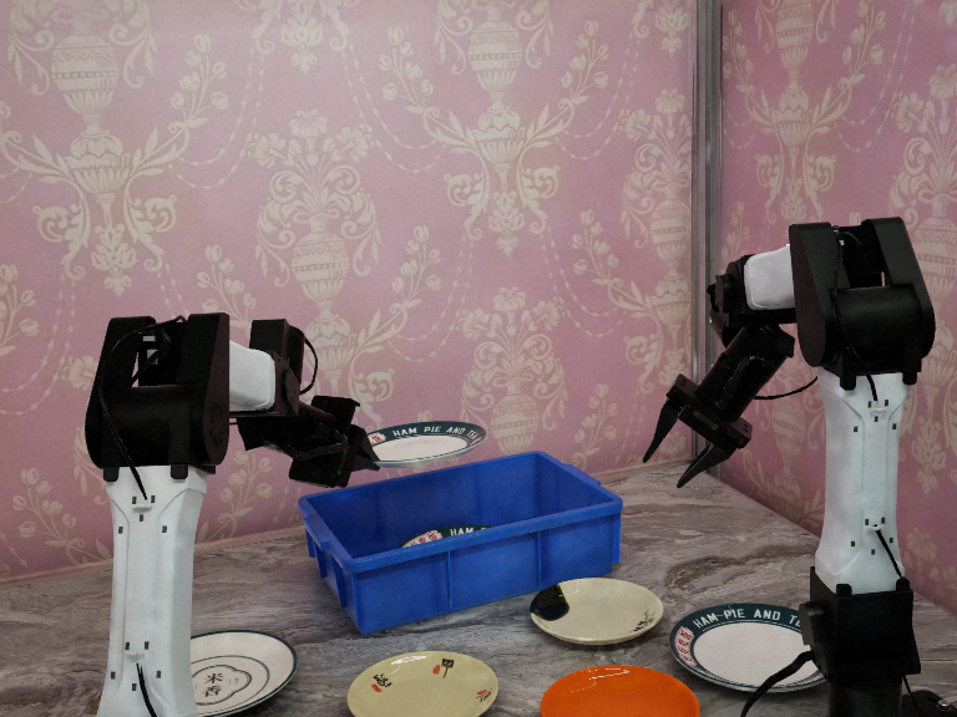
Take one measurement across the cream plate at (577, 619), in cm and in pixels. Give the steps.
Physical span: about 15.1 cm
Opposite edges: (529, 611), (664, 611)
Apparent span = 664 - 529 = 135 px
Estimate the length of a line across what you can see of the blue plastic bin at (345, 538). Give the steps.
Physical span: about 39.6 cm
Opposite edges: (316, 568), (622, 507)
Apparent span = sqrt((622 - 316)^2 + (568 - 507)^2) = 312 px
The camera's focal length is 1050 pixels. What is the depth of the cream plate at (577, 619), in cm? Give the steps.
Distance from the camera = focal length * physical span / apparent span = 1050 * 15.1 / 135 = 117.4 cm
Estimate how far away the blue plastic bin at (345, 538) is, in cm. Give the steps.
Distance from the camera = focal length * physical span / apparent span = 1050 * 39.6 / 312 = 133.3 cm
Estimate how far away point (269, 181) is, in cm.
143.7
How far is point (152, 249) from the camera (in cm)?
140.5
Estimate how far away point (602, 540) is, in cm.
130.6
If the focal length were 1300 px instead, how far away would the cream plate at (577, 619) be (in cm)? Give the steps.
Distance from the camera = focal length * physical span / apparent span = 1300 * 15.1 / 135 = 145.4 cm
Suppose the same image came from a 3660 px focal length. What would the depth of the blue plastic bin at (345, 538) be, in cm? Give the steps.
Distance from the camera = focal length * physical span / apparent span = 3660 * 39.6 / 312 = 464.5 cm
